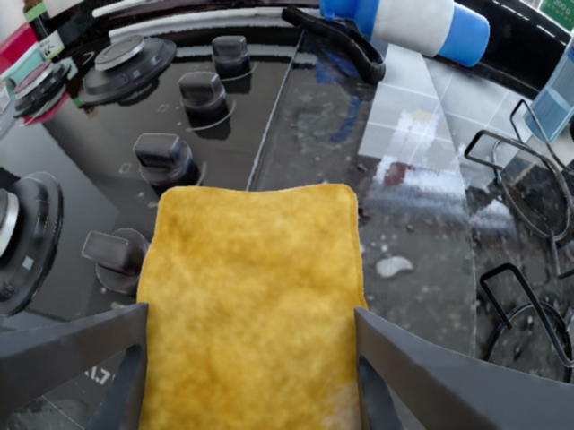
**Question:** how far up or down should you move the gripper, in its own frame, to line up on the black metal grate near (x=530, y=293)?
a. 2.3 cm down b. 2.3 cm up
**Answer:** a

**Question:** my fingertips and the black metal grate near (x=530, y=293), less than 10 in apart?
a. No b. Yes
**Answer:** b

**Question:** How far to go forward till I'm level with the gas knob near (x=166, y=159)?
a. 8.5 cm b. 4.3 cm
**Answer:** a

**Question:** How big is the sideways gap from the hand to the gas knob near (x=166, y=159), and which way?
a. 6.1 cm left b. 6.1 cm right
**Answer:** a

